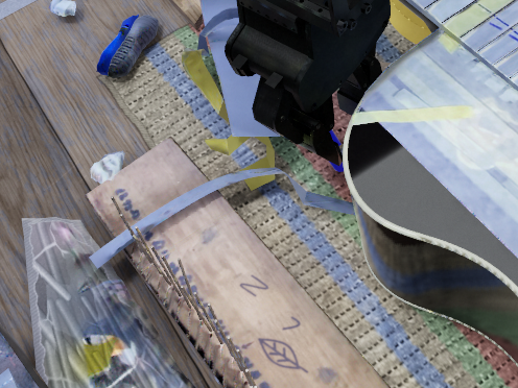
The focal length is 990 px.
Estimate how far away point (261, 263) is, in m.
0.61
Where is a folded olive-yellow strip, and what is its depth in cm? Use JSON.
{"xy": [228, 146], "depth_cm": 65.0}
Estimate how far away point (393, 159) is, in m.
0.56
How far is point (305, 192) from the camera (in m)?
0.67
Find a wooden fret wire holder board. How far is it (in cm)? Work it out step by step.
Location: (190, 261)
Endpoints: (184, 337), (276, 257)
Size in the image = √((276 − 184)² + (337 − 257)²) = 122 px
Real size ≈ 7.3 cm
Depth = focal length × real size / size in the image = 990 × 7.3 / 122 = 59.2 cm
